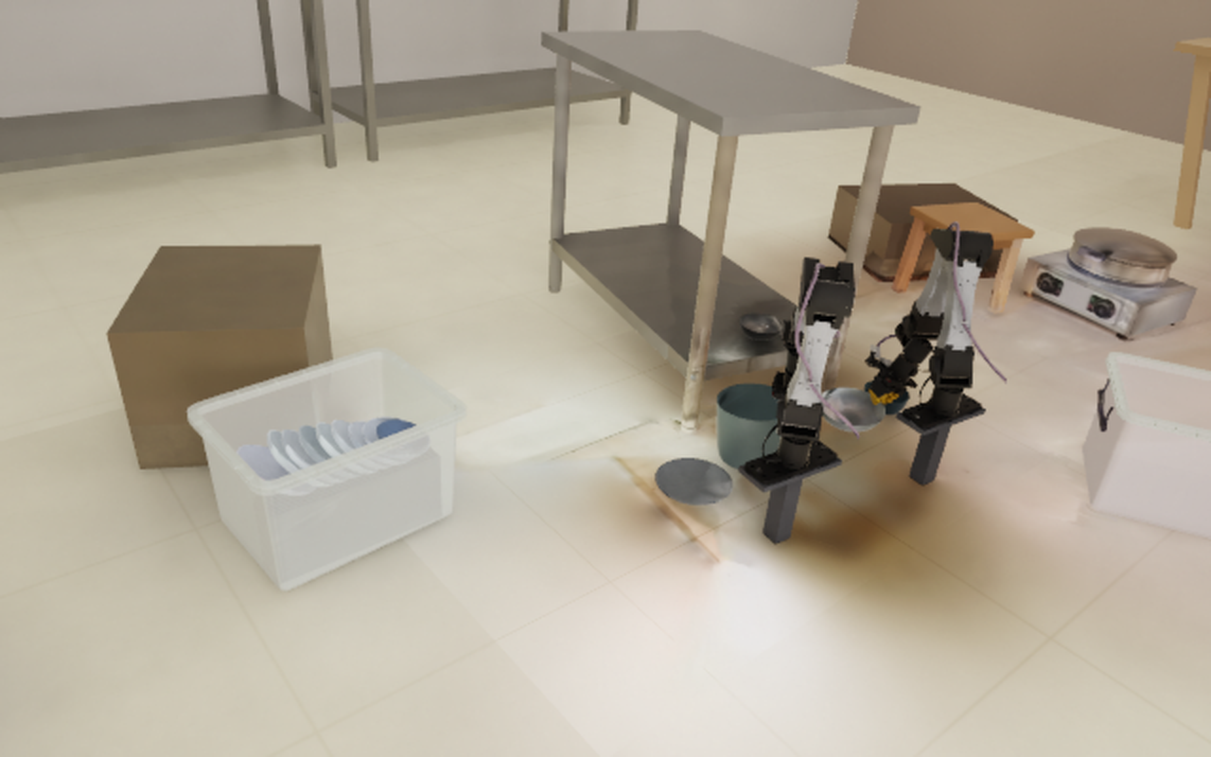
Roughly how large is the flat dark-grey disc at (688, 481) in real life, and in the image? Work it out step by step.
Real size ≈ 18.1 cm
Opposite edges: (654, 481), (732, 481)
Apparent size = 732 - 654 = 78 px
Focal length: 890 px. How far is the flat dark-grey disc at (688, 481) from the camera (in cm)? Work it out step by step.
Depth = focal length * real size / apparent size = 890 * 18.1 / 78 = 206.5 cm
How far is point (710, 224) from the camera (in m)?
1.962
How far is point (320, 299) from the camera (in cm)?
220.0
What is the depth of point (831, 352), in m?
2.329
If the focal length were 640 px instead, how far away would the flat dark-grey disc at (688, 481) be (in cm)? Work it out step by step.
Depth = focal length * real size / apparent size = 640 * 18.1 / 78 = 148.5 cm
